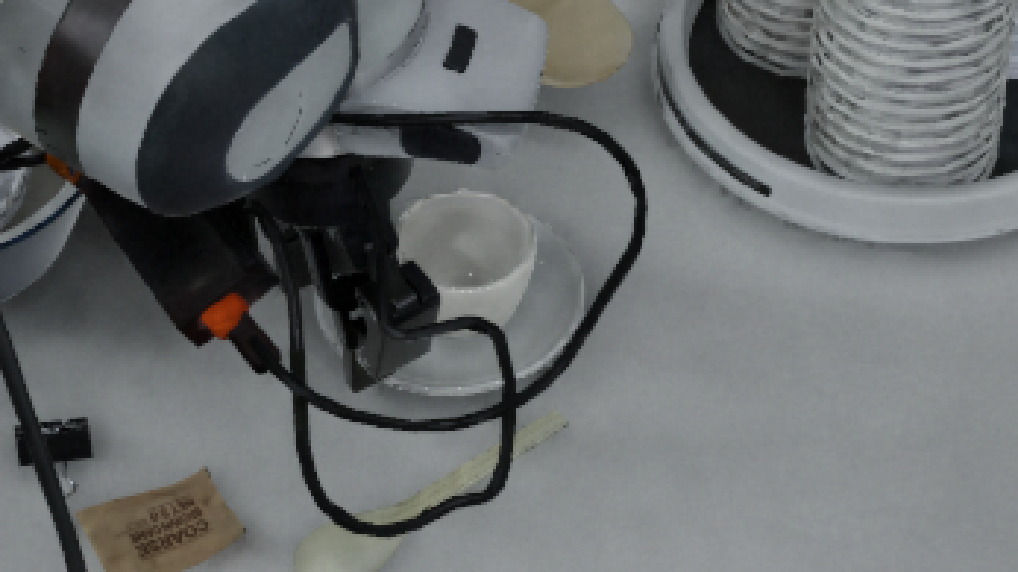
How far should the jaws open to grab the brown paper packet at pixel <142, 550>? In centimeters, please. About 6 centimeters.
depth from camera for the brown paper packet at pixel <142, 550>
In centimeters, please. About 149 centimeters.
